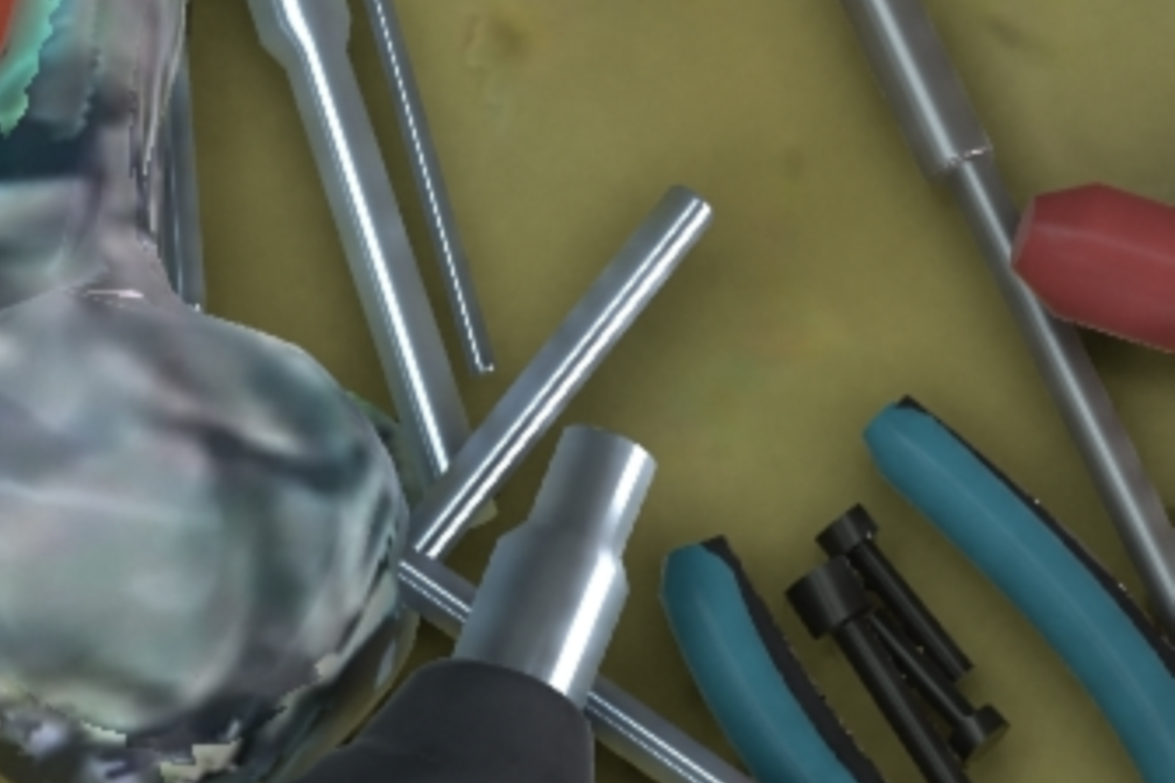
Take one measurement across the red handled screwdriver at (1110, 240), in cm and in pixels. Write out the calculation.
Actual span ≈ 2.2 cm
Edges: (1084, 324), (1126, 191)
Span in the image = √((1126 − 1084)² + (324 − 191)²) = 139 px
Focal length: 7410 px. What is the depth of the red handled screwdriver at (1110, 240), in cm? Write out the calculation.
Distance = focal length × actual span / span in the image = 7410 × 2.2 / 139 = 117.3 cm
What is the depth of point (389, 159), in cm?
116.8
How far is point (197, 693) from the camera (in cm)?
110.4
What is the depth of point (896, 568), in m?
1.148
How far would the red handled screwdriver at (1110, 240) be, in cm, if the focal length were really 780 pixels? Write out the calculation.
Distance = focal length × actual span / span in the image = 780 × 2.2 / 139 = 12.3 cm
